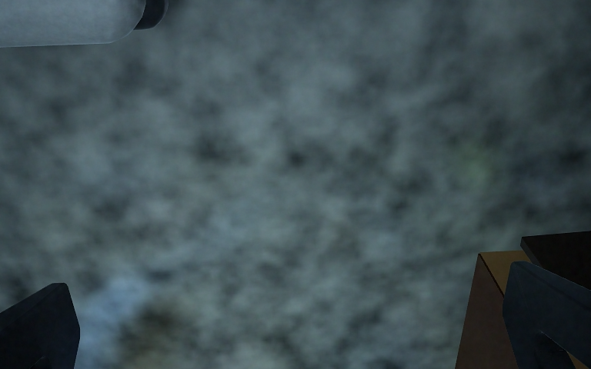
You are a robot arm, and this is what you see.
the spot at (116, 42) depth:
657 mm
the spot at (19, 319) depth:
92 mm
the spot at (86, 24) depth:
465 mm
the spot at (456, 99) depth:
720 mm
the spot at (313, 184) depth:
768 mm
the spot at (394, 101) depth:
716 mm
